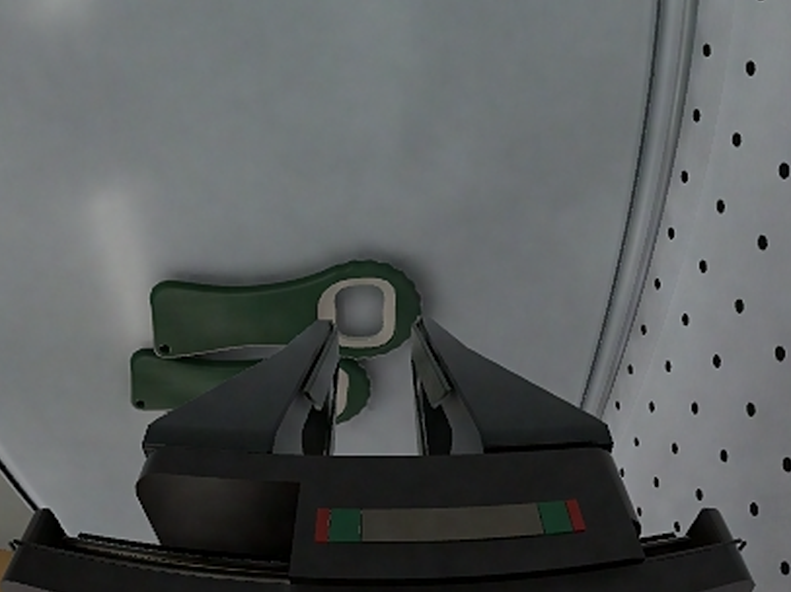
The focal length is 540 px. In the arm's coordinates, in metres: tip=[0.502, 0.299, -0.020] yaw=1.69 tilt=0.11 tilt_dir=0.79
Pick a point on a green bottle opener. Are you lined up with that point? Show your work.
Green bottle opener: pixel (203, 306)
Spot straight below the gripper: (366, 251)
Error right in the picture ~ -0.061 m
Error up in the picture ~ -0.017 m
Picture right, in the arm's axes = (cos(yaw), sin(yaw)) = (cos(1.69), sin(1.69)) = (-0.119, 0.993)
Picture up, in the arm's axes = (-sin(yaw), cos(yaw)) = (-0.993, -0.119)
Move = error right * picture right + error up * picture up = -0.061 * (-0.119, 0.993) + (-0.017) * (-0.993, -0.119) = (0.024, -0.059) m
Target = tip + move = (0.502, 0.299) + (0.024, -0.059) = (0.526, 0.240) m
Distance to move = sqrt(0.024**2 + (-0.059)**2) = 0.064 m
Lined up (within 0.02 m)? 0.064 >= 0.02, so no
